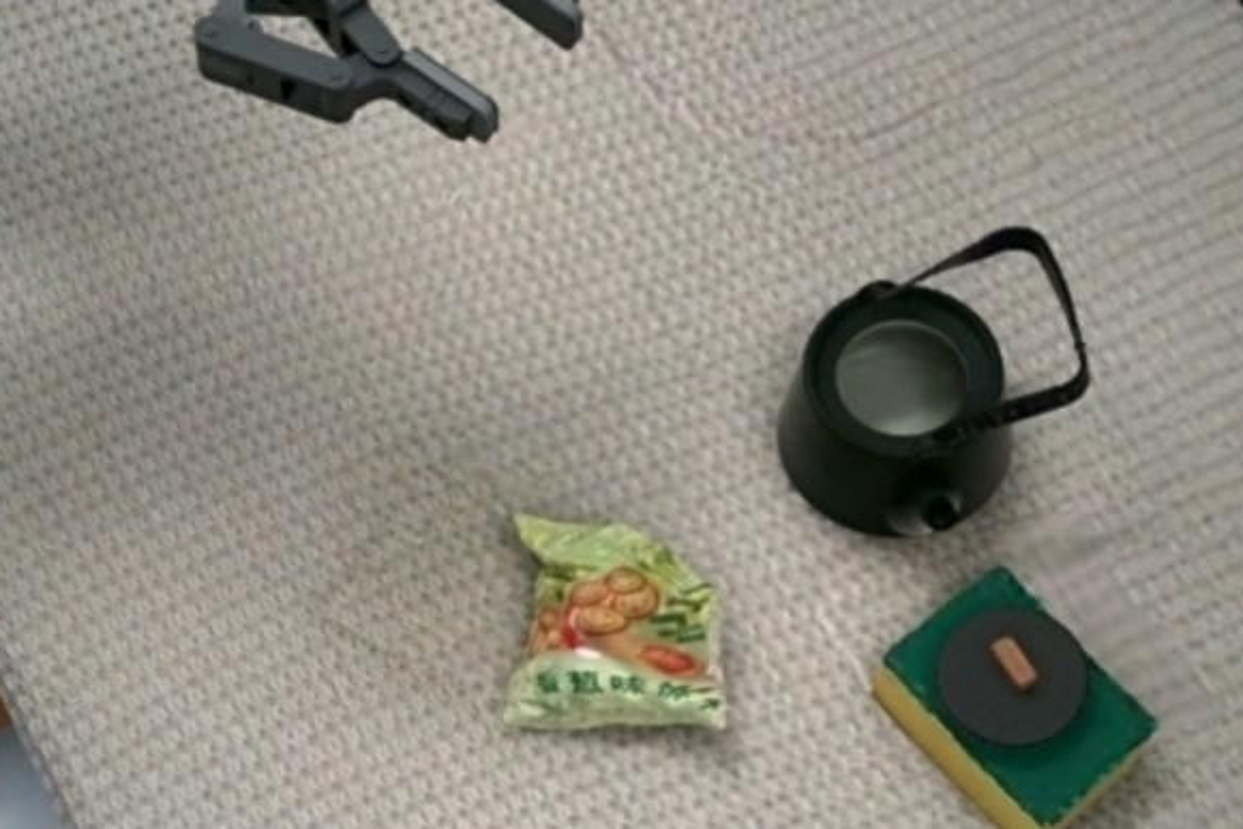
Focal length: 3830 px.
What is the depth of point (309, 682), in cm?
151.8
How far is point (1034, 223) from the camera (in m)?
1.595
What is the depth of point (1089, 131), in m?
1.611
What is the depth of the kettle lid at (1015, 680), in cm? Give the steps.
Physical span ≈ 5.9 cm
Opposite edges: (960, 625), (1065, 730)
Span in pixels = √((1065 - 960)² + (730 - 625)²) = 148 px
Depth = focal length · physical span / span in pixels = 3830 · 5.9 / 148 = 152.7 cm
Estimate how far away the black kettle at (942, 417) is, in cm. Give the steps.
Physical span ≈ 9.9 cm
Opposite edges: (886, 281), (980, 509)
Span in pixels = √((980 - 886)² + (509 - 281)²) = 247 px
Depth = focal length · physical span / span in pixels = 3830 · 9.9 / 247 = 153.5 cm
